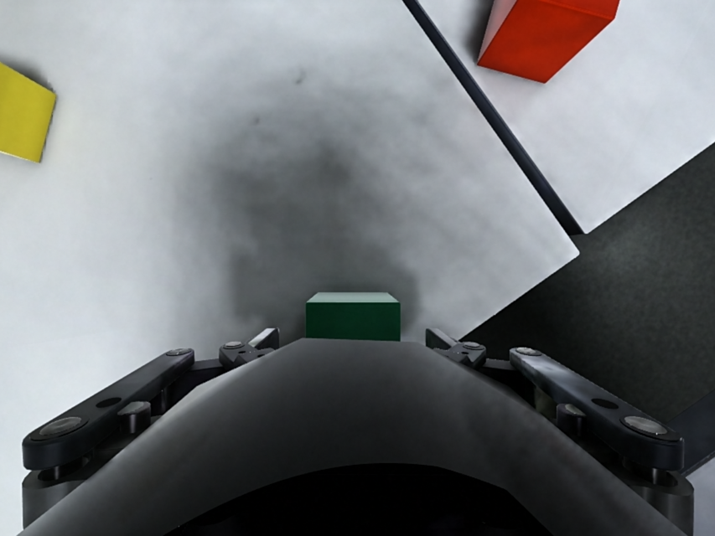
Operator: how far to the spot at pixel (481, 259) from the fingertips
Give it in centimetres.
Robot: 10.6 cm.
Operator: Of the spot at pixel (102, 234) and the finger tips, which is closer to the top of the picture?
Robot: The spot at pixel (102, 234).
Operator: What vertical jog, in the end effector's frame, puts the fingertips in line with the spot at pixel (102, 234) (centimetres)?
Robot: Up 6.8 cm.
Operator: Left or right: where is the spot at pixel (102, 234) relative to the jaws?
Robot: Left.
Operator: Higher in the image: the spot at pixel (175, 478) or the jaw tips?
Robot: The jaw tips.
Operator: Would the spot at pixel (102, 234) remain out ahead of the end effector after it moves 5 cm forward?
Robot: No.
